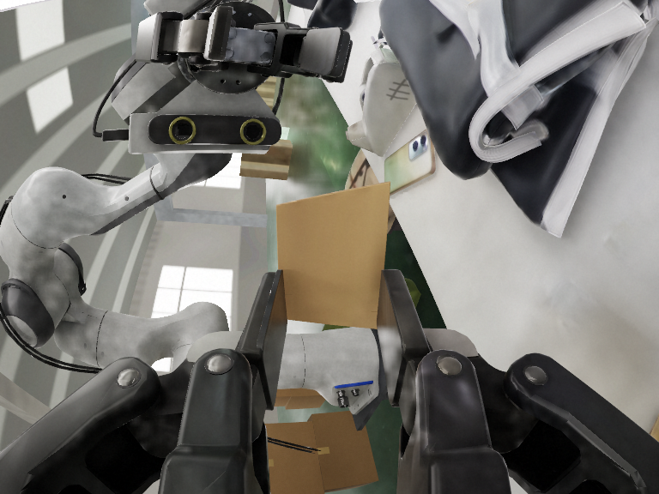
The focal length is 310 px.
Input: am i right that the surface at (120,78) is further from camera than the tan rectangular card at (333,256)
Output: yes
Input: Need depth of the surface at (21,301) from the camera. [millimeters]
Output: approximately 292 mm
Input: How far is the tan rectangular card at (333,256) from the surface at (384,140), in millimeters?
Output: approximately 553 mm
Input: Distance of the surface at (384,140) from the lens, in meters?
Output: approximately 0.591 m
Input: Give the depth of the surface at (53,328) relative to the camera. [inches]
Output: approximately 13.6 in
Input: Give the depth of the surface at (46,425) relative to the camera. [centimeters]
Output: approximately 3.3 cm
